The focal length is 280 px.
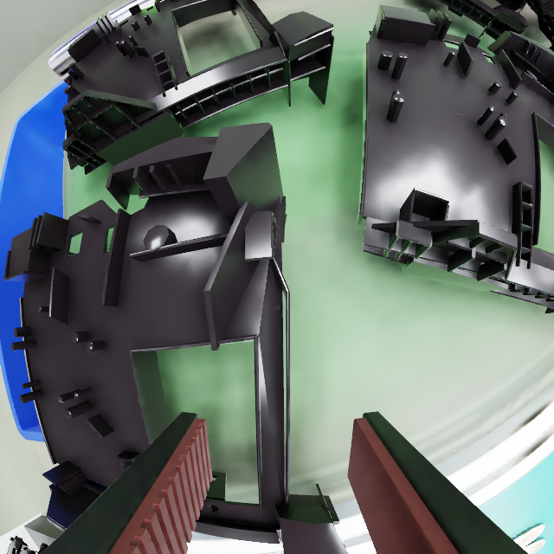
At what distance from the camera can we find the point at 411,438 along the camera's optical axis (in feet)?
0.416

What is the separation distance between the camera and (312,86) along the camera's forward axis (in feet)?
0.494

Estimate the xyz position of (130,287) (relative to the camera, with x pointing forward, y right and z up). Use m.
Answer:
(0.099, -0.058, -0.004)

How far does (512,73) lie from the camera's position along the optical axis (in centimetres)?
8.7

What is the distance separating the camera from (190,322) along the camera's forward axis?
9.7 cm

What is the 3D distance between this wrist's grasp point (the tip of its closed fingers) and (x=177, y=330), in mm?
56

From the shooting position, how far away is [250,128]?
7.2cm

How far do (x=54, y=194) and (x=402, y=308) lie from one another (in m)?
0.839

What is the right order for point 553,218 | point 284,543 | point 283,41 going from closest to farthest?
point 284,543 < point 283,41 < point 553,218

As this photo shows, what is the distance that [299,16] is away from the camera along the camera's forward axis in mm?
104

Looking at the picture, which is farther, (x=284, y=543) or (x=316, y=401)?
(x=316, y=401)

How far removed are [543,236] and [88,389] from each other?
284 mm

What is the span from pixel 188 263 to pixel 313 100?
0.141m

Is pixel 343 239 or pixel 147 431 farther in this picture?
pixel 343 239

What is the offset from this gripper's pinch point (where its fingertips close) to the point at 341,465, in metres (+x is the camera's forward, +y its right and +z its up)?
(0.064, 0.036, -0.058)

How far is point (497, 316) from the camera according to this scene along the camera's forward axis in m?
0.129

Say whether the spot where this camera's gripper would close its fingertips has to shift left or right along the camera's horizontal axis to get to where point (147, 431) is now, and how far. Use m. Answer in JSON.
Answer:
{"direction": "left", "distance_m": 0.054}

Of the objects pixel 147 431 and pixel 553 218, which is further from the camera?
pixel 553 218

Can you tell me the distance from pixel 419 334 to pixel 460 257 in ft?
0.209

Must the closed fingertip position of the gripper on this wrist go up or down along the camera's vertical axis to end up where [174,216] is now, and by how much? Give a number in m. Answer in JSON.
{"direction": "up", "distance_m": 0.073}

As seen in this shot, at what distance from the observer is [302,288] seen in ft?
0.475

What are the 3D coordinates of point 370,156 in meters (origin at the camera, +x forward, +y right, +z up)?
(0.108, 0.041, 0.052)

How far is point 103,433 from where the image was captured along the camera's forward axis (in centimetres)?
9.0

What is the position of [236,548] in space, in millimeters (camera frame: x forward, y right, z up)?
(111, -25, -168)

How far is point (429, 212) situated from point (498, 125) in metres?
0.058

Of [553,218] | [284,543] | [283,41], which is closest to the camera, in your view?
[284,543]

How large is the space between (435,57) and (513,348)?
0.180 meters
